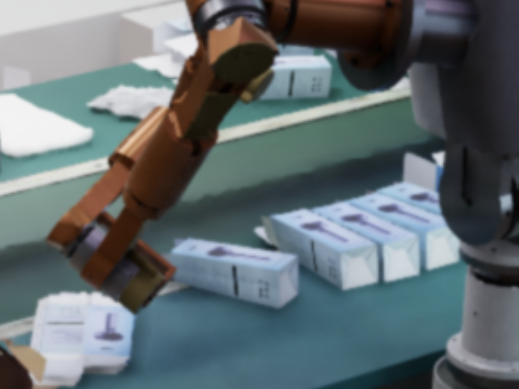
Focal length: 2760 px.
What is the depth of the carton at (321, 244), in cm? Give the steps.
Actual span ≈ 7.3 cm
Edges: (309, 268), (333, 221)
Apparent span = sqrt((333 - 309)^2 + (268 - 221)^2) = 53 px
Distance from the camera = focal length * actual span / apparent span = 2760 * 7.3 / 53 = 380.2 cm
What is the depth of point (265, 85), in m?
3.482
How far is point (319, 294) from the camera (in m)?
3.705
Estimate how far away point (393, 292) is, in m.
3.710
